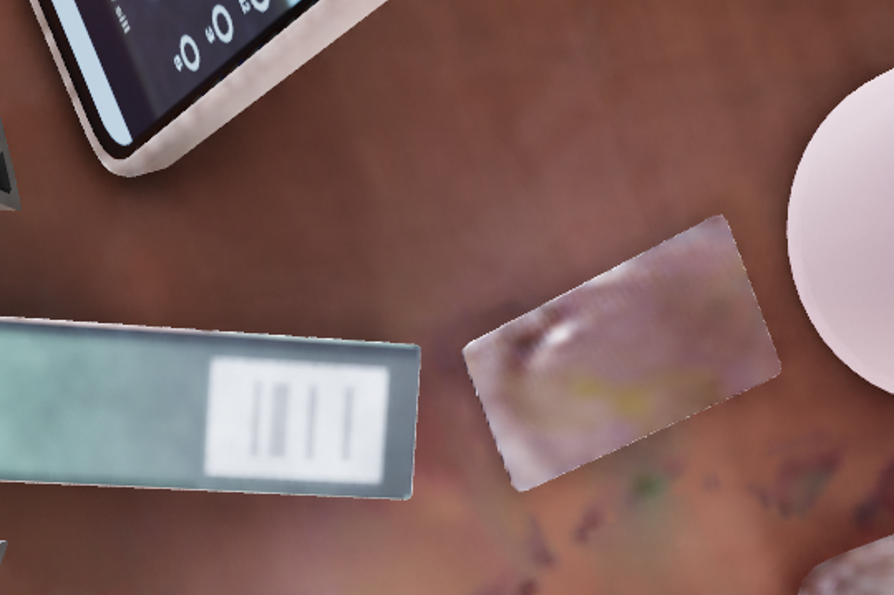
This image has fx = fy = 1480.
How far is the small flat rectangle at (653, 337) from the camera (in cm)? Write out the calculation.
True size ≈ 5.5 cm
Edges: (484, 415), (752, 293)
Size in the image = √((752 - 484)² + (415 - 293)²) = 294 px
Distance = focal length × true size / size in the image = 1480 × 5.5 / 294 = 27.7 cm
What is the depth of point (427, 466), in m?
0.263
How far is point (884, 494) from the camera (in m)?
0.282
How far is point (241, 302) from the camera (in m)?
0.256
